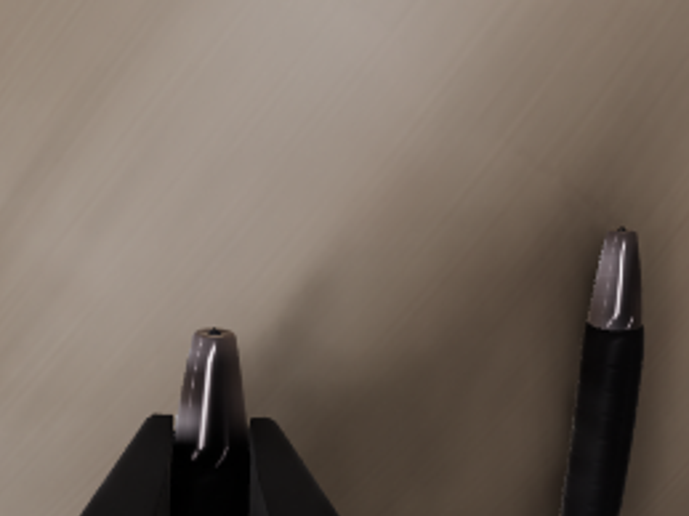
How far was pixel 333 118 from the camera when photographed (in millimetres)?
136

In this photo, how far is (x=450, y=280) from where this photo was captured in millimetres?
140

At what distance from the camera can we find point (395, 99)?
0.134 metres

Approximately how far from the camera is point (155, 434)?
0.094m

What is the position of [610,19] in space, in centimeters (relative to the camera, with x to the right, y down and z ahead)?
(4.5, -3.8, 13.0)

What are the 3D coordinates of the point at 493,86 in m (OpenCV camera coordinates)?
(0.025, -0.027, 0.133)

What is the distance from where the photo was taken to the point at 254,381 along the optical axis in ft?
0.476

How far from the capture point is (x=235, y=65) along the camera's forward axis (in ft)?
0.442

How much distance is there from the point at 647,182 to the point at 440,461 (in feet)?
0.195

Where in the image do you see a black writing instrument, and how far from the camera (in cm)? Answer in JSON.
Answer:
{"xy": [586, 485], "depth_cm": 13.4}

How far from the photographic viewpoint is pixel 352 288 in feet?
0.462

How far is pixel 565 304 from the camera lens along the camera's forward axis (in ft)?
0.457

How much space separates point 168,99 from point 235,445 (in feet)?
0.215
